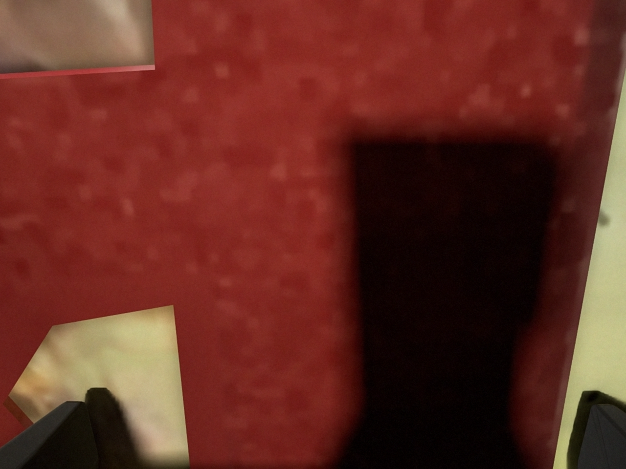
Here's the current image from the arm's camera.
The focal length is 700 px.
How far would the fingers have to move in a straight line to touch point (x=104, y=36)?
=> 6.6 cm.
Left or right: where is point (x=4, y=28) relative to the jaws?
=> Left.
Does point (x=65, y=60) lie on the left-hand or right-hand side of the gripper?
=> Left.
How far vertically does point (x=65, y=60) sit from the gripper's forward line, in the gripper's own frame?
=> Up 5.6 cm.
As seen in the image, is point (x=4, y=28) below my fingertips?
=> No.
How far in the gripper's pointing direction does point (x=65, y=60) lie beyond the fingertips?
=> 0.6 cm.
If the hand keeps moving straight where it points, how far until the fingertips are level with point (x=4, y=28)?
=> 0.6 cm.
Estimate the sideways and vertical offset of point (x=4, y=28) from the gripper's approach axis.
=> Left 4.1 cm, up 6.0 cm.
